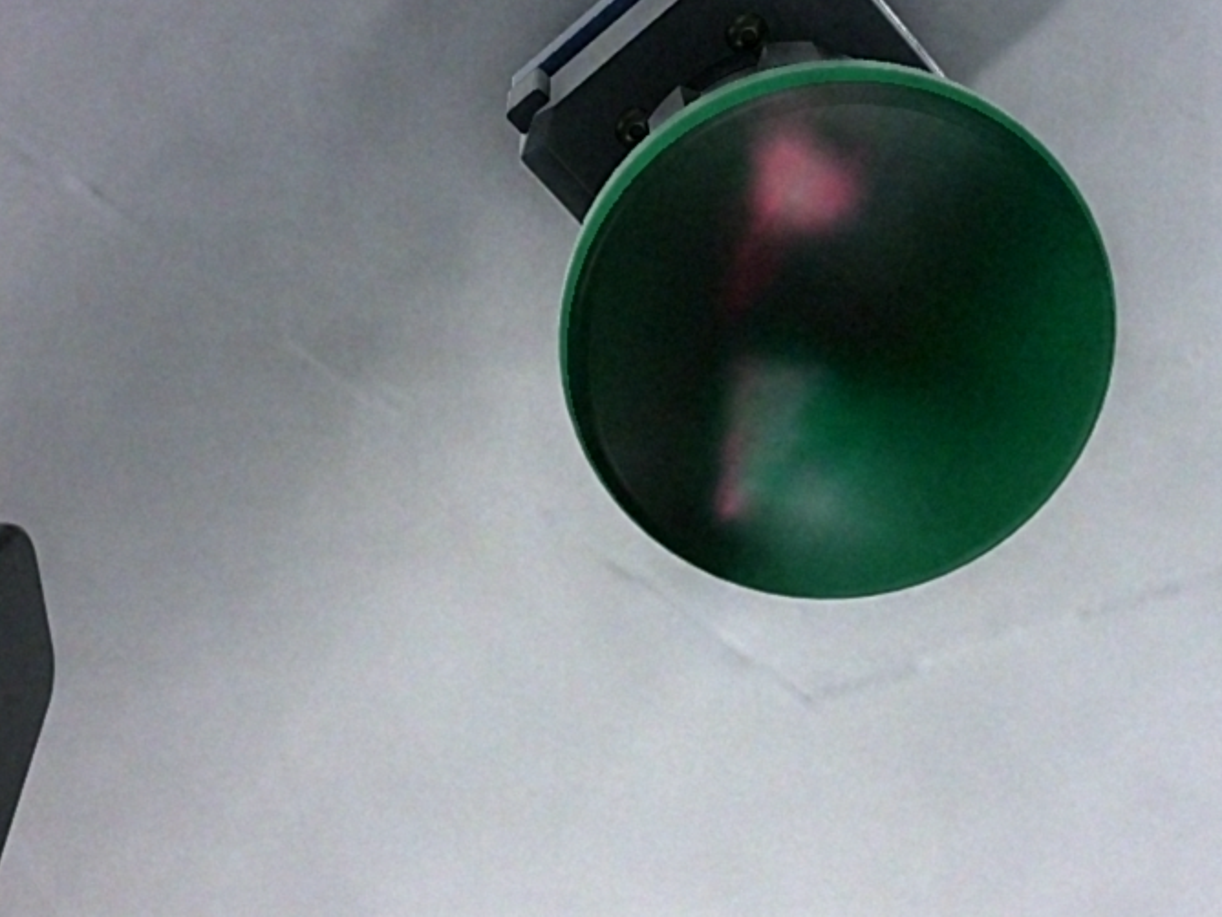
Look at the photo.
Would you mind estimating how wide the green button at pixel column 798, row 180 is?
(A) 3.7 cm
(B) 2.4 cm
A
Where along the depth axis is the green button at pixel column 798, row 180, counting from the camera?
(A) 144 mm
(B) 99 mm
A
